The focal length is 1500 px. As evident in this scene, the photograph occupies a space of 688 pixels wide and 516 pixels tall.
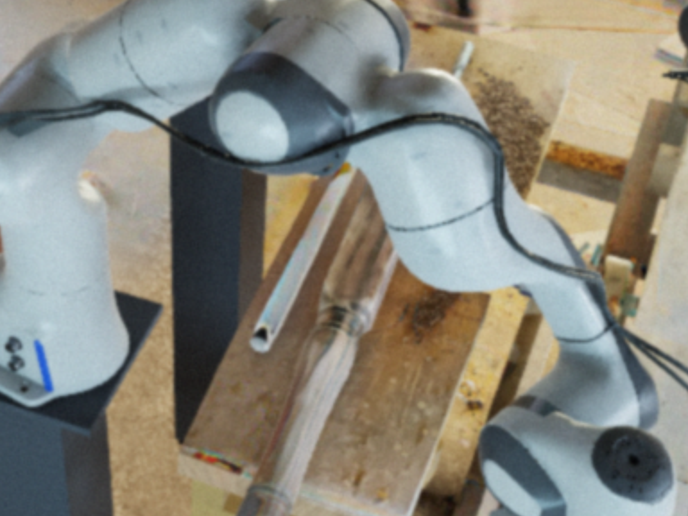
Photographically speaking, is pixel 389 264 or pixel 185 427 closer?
pixel 389 264

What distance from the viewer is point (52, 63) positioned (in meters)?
1.412

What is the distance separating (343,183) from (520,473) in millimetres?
803

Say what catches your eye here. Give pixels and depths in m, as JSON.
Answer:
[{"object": "turned wooden leg", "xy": [264, 507], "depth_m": 1.621}, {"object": "long metal bar", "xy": [344, 178], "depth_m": 2.044}]

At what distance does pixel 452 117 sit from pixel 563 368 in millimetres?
302

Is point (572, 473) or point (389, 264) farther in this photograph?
point (389, 264)

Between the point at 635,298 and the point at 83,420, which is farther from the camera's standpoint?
the point at 635,298

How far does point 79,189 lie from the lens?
1515 millimetres

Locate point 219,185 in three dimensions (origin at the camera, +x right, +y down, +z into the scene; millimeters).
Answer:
(-182, -106, 2189)

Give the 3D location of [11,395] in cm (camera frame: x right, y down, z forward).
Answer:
(-36.3, 15.0, 162.2)

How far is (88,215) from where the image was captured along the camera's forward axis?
1486mm

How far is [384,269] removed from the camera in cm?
187.8

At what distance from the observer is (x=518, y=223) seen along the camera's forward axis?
1.244 meters

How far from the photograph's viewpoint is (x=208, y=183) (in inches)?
86.38

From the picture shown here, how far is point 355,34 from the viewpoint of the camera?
4.036ft

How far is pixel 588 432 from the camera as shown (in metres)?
1.284

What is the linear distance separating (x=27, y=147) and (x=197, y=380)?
1.204 m

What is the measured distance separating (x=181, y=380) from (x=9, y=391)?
0.922 metres
